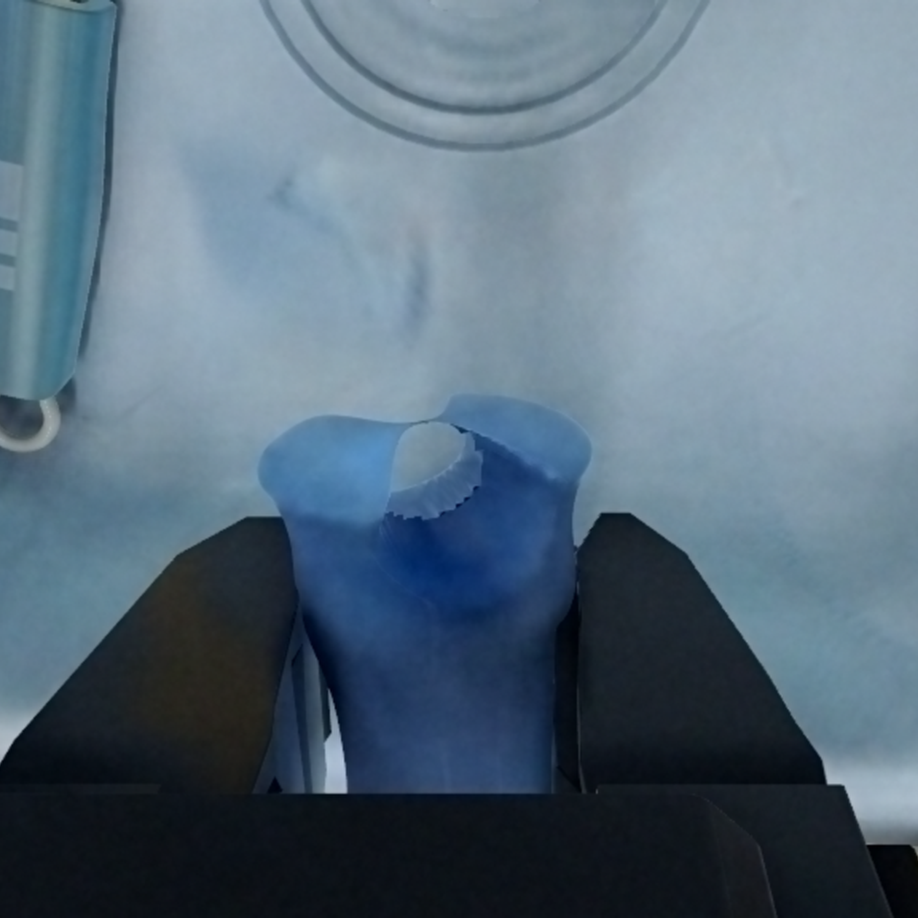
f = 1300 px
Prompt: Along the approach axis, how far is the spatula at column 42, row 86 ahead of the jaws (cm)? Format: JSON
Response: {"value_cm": 8.5}

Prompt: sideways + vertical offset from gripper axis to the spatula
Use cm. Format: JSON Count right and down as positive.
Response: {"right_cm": -5.7, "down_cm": -3.1}

